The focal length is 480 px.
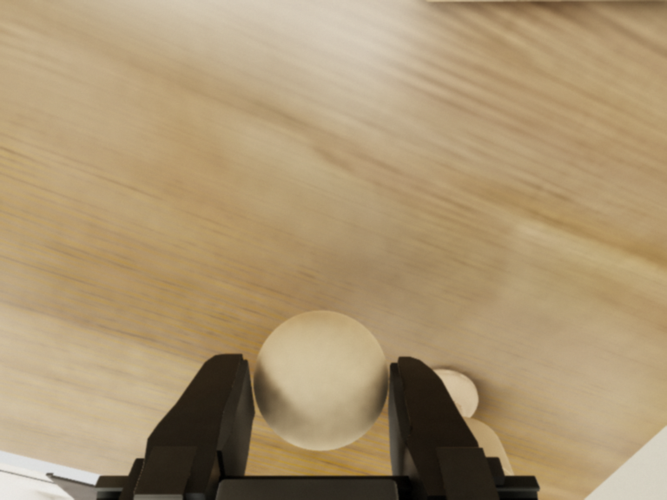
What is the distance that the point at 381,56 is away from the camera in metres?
0.166

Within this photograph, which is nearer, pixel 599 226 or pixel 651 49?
pixel 651 49

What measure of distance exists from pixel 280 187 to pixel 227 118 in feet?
0.107

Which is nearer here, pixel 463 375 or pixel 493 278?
pixel 493 278

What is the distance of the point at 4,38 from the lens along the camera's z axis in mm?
163

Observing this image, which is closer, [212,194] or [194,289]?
[212,194]

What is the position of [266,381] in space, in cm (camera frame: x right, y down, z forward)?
(-1.9, 3.7, 13.5)

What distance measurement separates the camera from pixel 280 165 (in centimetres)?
18.5

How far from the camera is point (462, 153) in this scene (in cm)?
18.3

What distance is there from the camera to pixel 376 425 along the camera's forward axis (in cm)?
25.8

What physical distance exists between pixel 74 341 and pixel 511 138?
0.701ft

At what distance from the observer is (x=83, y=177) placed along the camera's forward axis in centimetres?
18.8

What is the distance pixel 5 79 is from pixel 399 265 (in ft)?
0.534

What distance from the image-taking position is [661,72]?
0.552 ft

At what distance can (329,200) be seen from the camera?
19.3 centimetres

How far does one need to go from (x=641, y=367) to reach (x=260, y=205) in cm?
20.1

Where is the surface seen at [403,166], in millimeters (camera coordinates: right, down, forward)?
(27, -32, 185)
